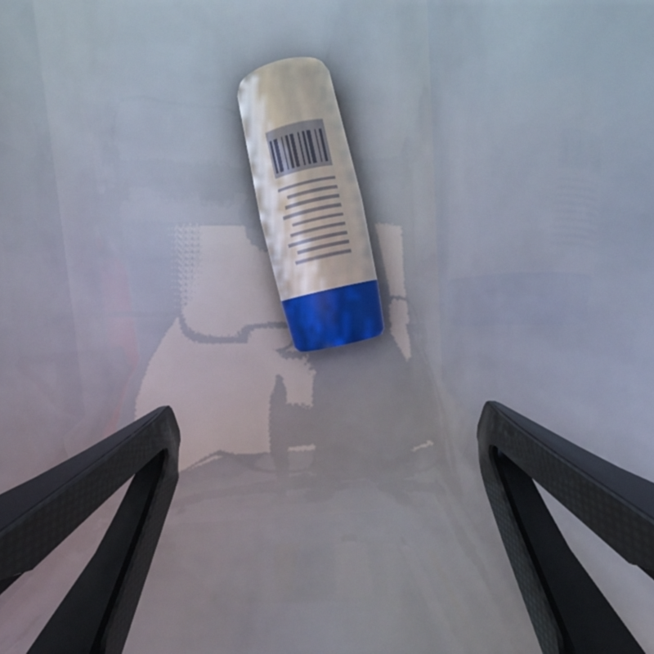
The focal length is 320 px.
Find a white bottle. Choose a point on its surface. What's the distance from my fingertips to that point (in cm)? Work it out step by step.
Where the fingertips would meet: pixel (325, 424), depth ≈ 9.6 cm
White bottle: pixel (298, 153), depth ≈ 16.4 cm
Ahead = object depth - fingertip depth = 16.4 - 9.6 = 6.8 cm
Right of the fingertips ≈ -1.3 cm
Down from the fingertips ≈ -11.8 cm
Straight-line distance = sqrt(ahead^2 + right^2 + down^2) = sqrt(6.8^2 + (-1.3)^2 + (-11.8)^2) = 13.7 cm
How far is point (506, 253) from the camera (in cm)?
14.7
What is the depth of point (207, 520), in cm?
18.1
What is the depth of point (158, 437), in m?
0.086
